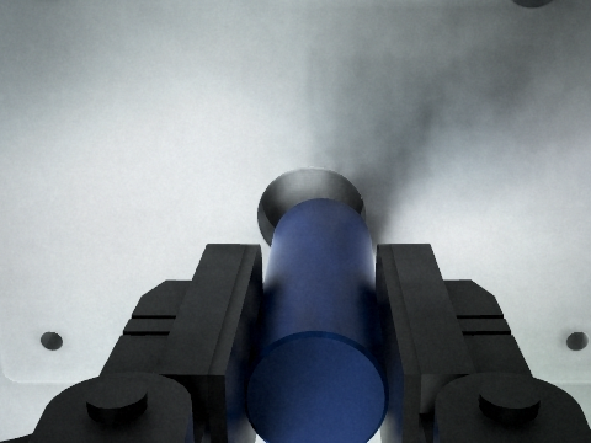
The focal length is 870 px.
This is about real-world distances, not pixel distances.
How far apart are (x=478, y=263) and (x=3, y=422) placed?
0.317ft

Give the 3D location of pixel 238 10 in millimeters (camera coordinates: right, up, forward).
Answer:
(-8, 30, 125)

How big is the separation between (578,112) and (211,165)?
57 millimetres

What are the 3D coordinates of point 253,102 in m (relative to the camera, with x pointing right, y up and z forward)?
(-0.006, 0.018, 0.131)

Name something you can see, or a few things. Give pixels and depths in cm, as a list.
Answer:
- blue peg (328,362): 9.3 cm

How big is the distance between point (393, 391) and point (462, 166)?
5.4 cm

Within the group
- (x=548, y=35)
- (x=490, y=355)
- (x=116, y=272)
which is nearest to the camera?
(x=490, y=355)

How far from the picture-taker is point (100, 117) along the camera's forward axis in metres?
0.133

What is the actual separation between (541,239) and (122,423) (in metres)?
0.089

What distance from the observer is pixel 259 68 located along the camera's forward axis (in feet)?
0.423

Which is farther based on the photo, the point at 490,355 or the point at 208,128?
the point at 208,128

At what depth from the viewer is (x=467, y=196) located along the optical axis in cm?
13.6

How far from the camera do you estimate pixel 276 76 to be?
0.424 feet

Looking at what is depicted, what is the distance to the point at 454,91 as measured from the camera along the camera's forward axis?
0.129 m

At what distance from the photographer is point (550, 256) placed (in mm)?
140

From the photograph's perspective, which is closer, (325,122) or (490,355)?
(490,355)

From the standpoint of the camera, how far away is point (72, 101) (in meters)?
0.132

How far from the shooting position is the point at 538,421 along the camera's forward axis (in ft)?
0.225
